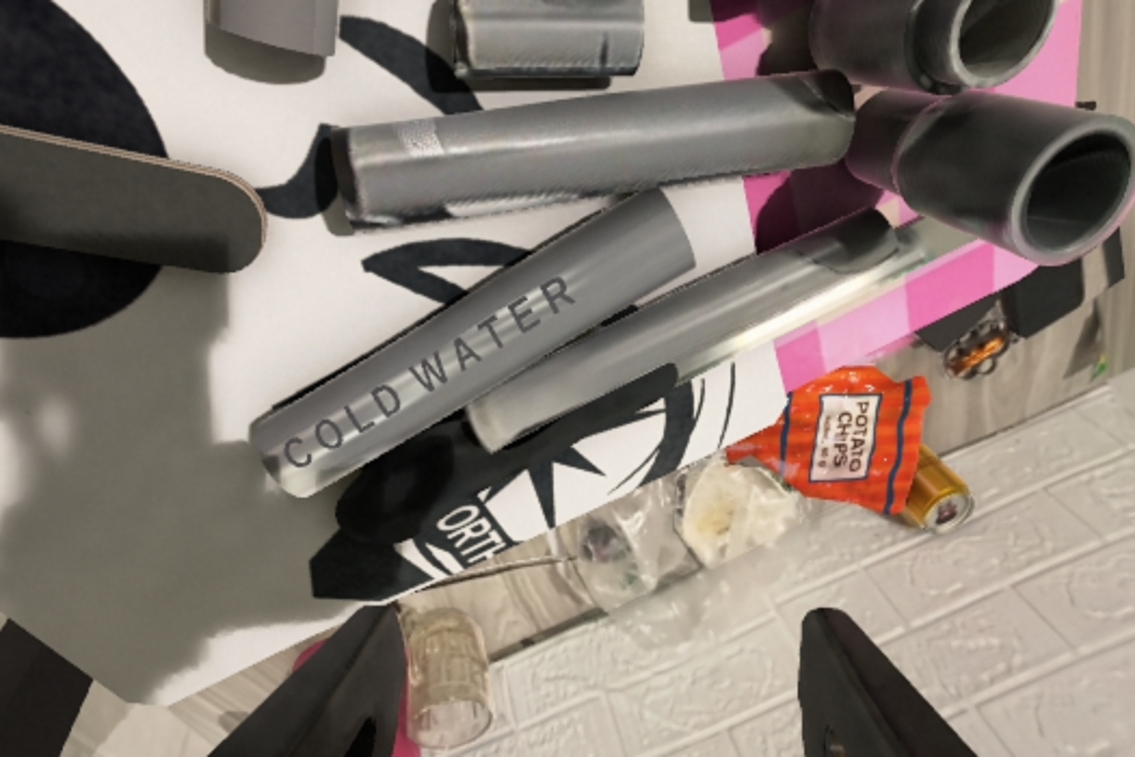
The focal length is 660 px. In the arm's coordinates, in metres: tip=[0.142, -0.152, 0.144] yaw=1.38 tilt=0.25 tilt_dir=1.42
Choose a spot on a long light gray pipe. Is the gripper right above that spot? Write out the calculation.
Long light gray pipe: at (712, 321)
Where the gripper would land: (502, 304)
Error right in the image: about 0.071 m
Error up in the image: about -0.016 m
Image right, in the arm's axes = (cos(yaw), sin(yaw)) = (cos(1.38), sin(1.38)) = (0.190, 0.982)
Image up, in the arm's axes = (-sin(yaw), cos(yaw)) = (-0.982, 0.190)
Move = error right * image right + error up * image up = 0.071 * (0.190, 0.982) + (-0.016) * (-0.982, 0.190) = (0.029, 0.067) m
Goal = tip + move = (0.142, -0.152) + (0.029, 0.067) = (0.171, -0.085) m
Distance to move = sqrt(0.029^2 + 0.067^2) = 0.073 m
Lined up (within 0.02 m)? 0.073 >= 0.02, so no
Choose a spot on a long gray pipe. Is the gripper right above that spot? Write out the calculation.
Long gray pipe: at (757, 109)
Where the gripper would land: (502, 304)
Error right in the image: about 0.076 m
Error up in the image: about 0.051 m
Image right, in the arm's axes = (cos(yaw), sin(yaw)) = (cos(1.38), sin(1.38)) = (0.190, 0.982)
Image up, in the arm's axes = (-sin(yaw), cos(yaw)) = (-0.982, 0.190)
Move = error right * image right + error up * image up = 0.076 * (0.190, 0.982) + 0.051 * (-0.982, 0.190) = (-0.036, 0.084) m
Goal = tip + move = (0.142, -0.152) + (-0.036, 0.084) = (0.106, -0.068) m
Distance to move = sqrt((-0.036)^2 + 0.084^2) = 0.091 m
Lined up (within 0.02 m)? 0.091 >= 0.02, so no
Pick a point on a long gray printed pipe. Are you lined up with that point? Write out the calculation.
Long gray printed pipe: at (314, 455)
Where the gripper would land: (502, 304)
Error right in the image: about -0.063 m
Error up in the image: about -0.043 m
Image right, in the arm's axes = (cos(yaw), sin(yaw)) = (cos(1.38), sin(1.38)) = (0.190, 0.982)
Image up, in the arm's axes = (-sin(yaw), cos(yaw)) = (-0.982, 0.190)
Move = error right * image right + error up * image up = -0.063 * (0.190, 0.982) + (-0.043) * (-0.982, 0.190) = (0.030, -0.070) m
Goal = tip + move = (0.142, -0.152) + (0.030, -0.070) = (0.172, -0.222) m
Distance to move = sqrt(0.030^2 + (-0.070)^2) = 0.076 m
Lined up (within 0.02 m)? 0.076 >= 0.02, so no
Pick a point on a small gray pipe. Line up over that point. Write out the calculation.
Small gray pipe: at (491, 24)
Where the gripper would land: (502, 304)
Error right in the image: about 0.003 m
Error up in the image: about 0.073 m
Image right, in the arm's axes = (cos(yaw), sin(yaw)) = (cos(1.38), sin(1.38)) = (0.190, 0.982)
Image up, in the arm's axes = (-sin(yaw), cos(yaw)) = (-0.982, 0.190)
Move = error right * image right + error up * image up = 0.003 * (0.190, 0.982) + 0.073 * (-0.982, 0.190) = (-0.071, 0.017) m
Goal = tip + move = (0.142, -0.152) + (-0.071, 0.017) = (0.071, -0.135) m
Distance to move = sqrt((-0.071)^2 + 0.017^2) = 0.073 m
Lined up before the move (within 0.02 m)? 0.073 >= 0.02, so no
